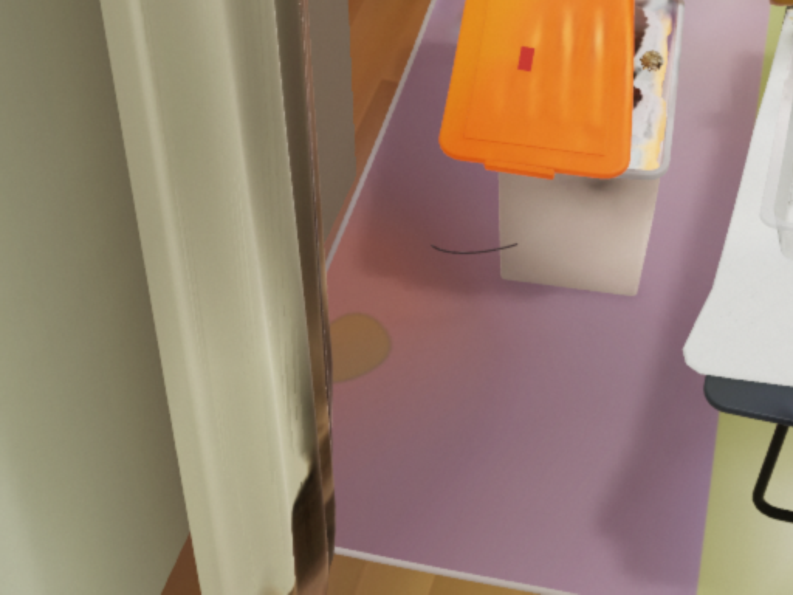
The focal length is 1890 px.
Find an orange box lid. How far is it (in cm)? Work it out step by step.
Position in the image: (572, 115)
Edges: (455, 52), (633, 80)
Size in pixels = √((633 - 455)² + (80 - 52)²) = 180 px
Real size ≈ 31.6 cm
Depth = focal length · real size / size in pixels = 1890 · 31.6 / 180 = 331.8 cm
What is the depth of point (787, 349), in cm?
283.0
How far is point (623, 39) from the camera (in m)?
3.335
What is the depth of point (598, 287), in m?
3.410
